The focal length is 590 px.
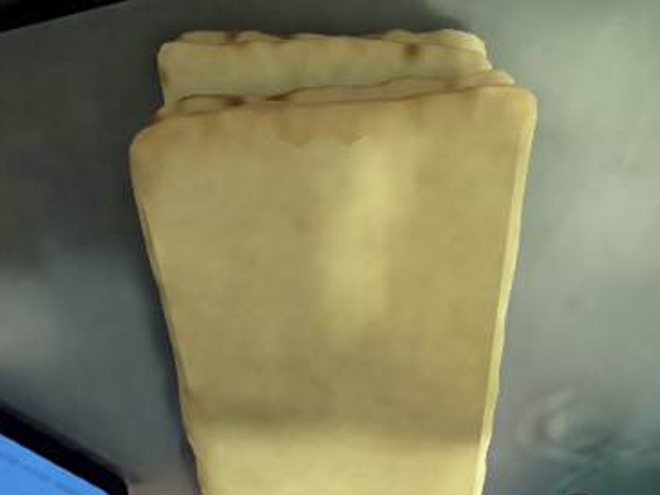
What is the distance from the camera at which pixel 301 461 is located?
129mm

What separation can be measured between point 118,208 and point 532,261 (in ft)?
0.392

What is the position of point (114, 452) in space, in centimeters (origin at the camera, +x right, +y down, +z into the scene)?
(-8.1, 7.8, 21.2)

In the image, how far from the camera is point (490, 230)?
0.339 ft

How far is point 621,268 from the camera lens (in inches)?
6.76

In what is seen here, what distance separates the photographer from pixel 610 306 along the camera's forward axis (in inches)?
6.97

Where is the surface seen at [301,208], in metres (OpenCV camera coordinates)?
(-0.005, -0.006, 0.103)

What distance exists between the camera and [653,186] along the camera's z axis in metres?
0.161

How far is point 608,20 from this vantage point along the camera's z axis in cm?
14.6

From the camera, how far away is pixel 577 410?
0.639 ft

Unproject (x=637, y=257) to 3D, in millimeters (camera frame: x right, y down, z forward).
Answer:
(89, 4, 170)

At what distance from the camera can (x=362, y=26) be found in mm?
148

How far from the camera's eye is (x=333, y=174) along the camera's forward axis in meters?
0.100
